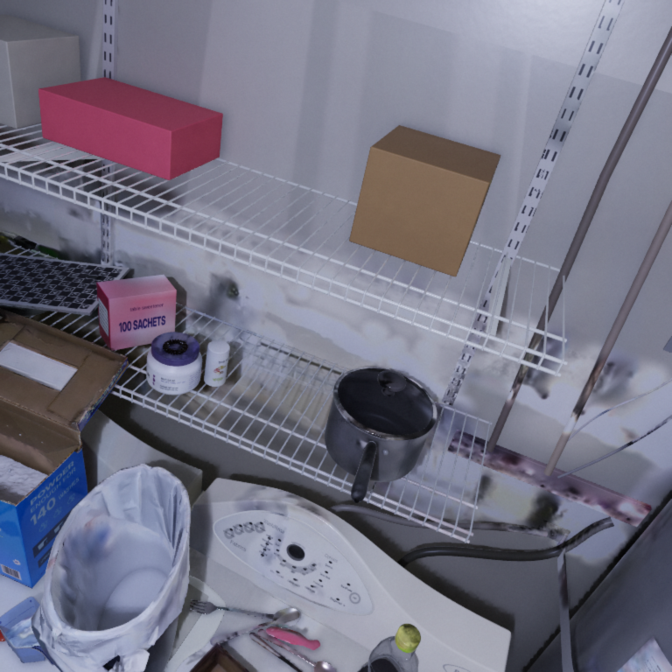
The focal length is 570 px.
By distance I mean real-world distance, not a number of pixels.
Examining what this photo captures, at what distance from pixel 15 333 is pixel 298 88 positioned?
0.721 meters

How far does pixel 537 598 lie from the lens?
143.1cm

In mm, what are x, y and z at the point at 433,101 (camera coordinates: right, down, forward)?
(163, -391, 952)

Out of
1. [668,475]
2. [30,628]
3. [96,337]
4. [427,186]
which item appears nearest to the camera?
[427,186]

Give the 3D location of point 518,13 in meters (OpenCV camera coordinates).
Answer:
(0.273, -0.483, 0.854)

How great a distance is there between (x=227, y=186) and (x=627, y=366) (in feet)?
2.784

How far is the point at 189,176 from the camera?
46.32 inches

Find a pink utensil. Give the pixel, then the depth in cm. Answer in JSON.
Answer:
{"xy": [297, 639], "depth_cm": 106.1}

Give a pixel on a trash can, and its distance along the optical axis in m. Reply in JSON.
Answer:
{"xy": [108, 535], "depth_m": 0.998}

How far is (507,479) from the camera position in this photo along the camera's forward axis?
1.283 meters

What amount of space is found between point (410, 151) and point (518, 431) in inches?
25.94

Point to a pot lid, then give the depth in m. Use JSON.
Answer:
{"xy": [398, 409], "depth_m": 0.978}

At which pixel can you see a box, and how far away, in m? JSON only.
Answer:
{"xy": [420, 169], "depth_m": 0.826}

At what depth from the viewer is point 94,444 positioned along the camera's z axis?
122.3 centimetres

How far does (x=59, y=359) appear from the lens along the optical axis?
1099mm

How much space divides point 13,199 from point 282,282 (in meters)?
0.705

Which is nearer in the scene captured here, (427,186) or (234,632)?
(427,186)

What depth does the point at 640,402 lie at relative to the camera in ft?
3.573

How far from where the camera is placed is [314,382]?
1333 millimetres

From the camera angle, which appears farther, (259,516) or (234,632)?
(259,516)

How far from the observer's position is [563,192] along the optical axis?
954 millimetres
